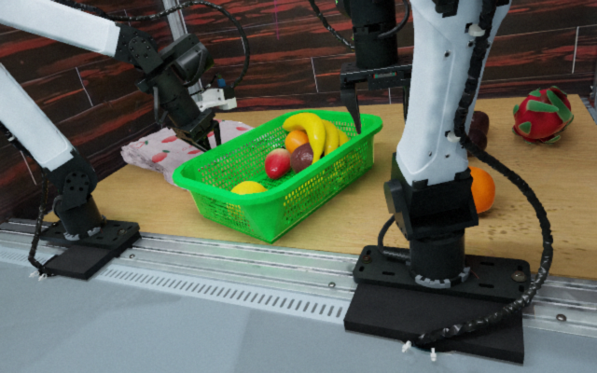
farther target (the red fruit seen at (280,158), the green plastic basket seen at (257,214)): The red fruit
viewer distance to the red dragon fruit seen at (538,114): 74.7 centimeters
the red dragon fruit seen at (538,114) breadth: 9.3 centimeters
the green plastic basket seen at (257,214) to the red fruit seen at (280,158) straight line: 24.6 centimeters
